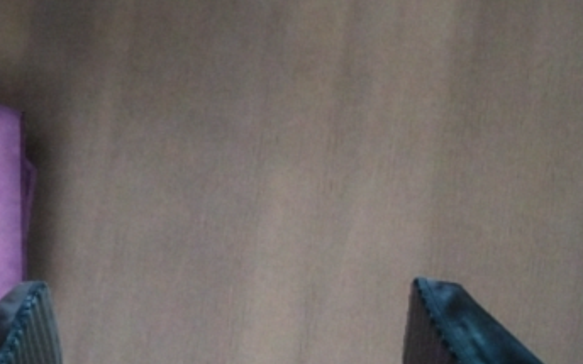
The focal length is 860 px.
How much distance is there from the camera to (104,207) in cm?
16.2

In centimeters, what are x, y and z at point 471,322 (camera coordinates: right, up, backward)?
(1.8, -1.4, -8.9)

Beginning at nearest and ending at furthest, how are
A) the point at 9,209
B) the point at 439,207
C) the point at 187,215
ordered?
the point at 9,209
the point at 187,215
the point at 439,207

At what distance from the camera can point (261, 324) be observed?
17.6 centimetres

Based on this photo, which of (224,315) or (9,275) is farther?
(224,315)

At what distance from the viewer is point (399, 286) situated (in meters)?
0.189

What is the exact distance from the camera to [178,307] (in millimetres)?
168

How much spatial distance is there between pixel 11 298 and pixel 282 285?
91 mm

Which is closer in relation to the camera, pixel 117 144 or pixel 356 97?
pixel 117 144

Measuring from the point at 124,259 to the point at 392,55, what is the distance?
0.073m

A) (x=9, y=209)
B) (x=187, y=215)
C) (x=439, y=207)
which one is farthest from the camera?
(x=439, y=207)

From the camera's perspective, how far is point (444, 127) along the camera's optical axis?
19.3 cm

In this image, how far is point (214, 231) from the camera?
0.562 feet

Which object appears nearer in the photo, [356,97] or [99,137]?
[99,137]

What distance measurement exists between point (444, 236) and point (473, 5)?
2.04 inches

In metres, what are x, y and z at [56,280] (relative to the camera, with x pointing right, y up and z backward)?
(-0.044, -0.019, -0.158)

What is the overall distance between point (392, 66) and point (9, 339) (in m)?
0.123

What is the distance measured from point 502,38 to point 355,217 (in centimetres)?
5.5

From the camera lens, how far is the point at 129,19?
0.535 ft

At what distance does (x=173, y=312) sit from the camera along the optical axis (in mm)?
168

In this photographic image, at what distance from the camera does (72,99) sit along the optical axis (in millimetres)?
159

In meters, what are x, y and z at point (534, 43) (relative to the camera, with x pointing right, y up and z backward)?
(0.055, 0.032, -0.203)
